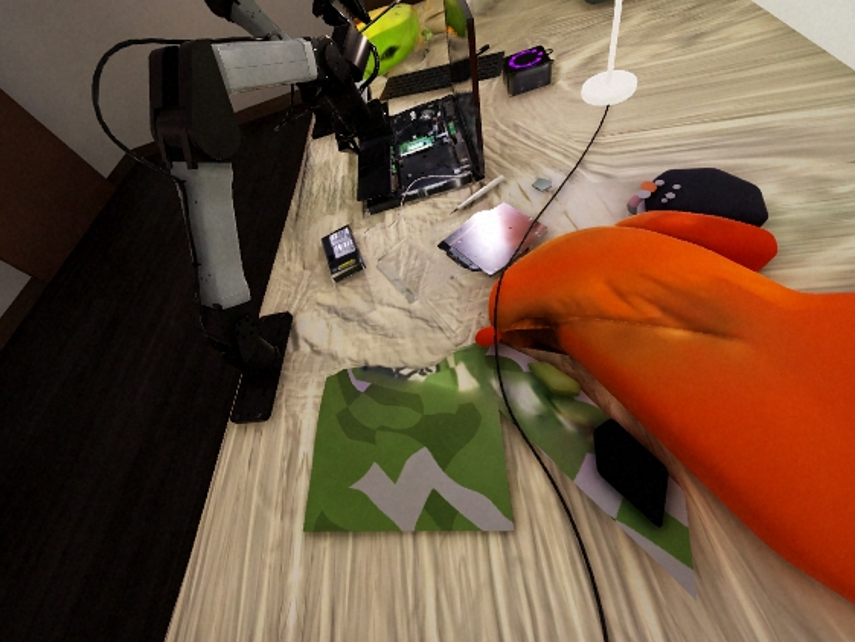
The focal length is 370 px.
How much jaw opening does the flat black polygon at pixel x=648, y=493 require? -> 5.3 cm
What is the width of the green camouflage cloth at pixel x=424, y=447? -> 26.0 cm
